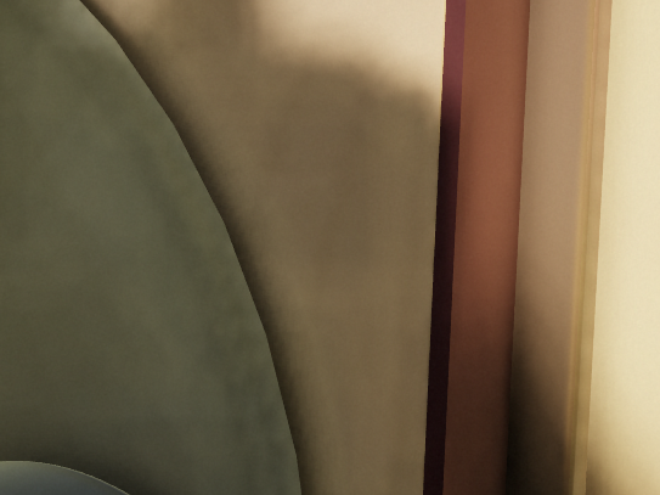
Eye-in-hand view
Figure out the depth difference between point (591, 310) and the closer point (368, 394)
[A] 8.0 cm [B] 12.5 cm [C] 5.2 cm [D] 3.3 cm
[D] 3.3 cm
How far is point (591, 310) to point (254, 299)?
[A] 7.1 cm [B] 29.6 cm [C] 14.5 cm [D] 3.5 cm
[A] 7.1 cm
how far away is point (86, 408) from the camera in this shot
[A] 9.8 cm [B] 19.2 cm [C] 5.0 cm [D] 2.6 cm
[B] 19.2 cm
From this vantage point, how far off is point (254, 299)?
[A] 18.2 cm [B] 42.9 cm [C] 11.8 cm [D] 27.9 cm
[A] 18.2 cm
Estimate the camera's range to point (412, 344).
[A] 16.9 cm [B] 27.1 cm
[A] 16.9 cm
